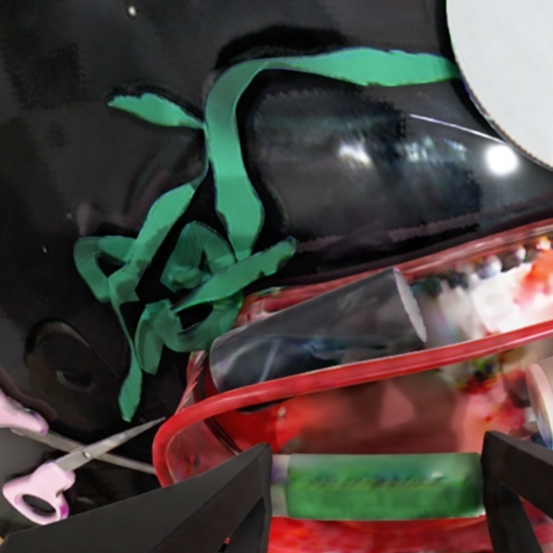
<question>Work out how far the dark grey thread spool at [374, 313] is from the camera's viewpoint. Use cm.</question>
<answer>About 9.2 centimeters.</answer>
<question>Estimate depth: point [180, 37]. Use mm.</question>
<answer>Estimated at 100 millimeters.</answer>
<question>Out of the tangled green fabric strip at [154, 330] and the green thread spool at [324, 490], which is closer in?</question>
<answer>I'd say the green thread spool.</answer>
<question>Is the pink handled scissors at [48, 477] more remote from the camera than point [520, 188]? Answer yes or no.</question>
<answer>Yes</answer>
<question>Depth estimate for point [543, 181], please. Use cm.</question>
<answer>10.0 centimeters from the camera.</answer>
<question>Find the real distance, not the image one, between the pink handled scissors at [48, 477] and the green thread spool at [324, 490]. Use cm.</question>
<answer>It's about 11.2 centimeters.</answer>
